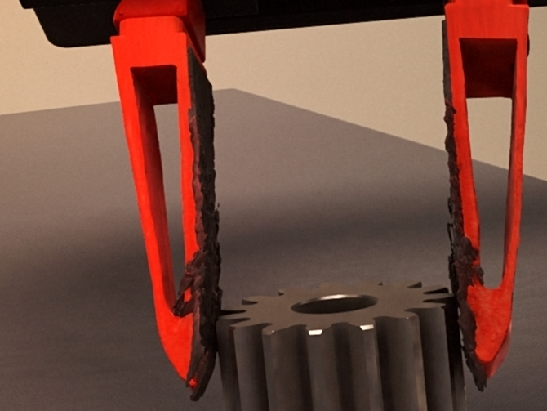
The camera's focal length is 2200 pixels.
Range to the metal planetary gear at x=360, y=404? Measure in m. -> 0.368 m
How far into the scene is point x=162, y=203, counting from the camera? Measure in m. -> 0.396 m
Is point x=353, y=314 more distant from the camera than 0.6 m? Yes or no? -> No
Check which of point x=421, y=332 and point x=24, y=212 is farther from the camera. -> Point x=24, y=212
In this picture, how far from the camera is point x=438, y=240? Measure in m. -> 0.852 m
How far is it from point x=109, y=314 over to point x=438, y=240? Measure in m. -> 0.150 m
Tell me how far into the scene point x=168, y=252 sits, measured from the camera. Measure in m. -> 0.392 m
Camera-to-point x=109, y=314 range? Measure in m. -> 0.766 m
